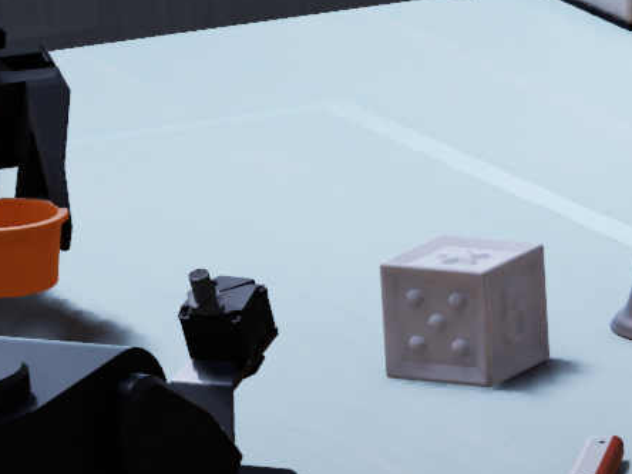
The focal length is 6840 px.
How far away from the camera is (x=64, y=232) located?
10.027ft

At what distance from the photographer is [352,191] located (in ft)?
11.04

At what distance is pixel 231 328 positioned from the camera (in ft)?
8.12

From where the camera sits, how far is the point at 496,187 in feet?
11.01

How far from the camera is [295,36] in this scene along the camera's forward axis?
146.90 inches

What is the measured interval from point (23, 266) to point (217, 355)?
0.56 meters

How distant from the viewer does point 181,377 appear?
97.72 inches

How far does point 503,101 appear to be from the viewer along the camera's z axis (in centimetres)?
354.1

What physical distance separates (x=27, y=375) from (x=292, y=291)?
854 millimetres

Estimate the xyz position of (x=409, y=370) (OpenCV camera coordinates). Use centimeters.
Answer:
(4.1, 5.9, 300.6)

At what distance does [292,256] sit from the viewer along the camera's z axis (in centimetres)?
324.2

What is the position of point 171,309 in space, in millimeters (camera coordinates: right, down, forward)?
(-67, 34, 3157)
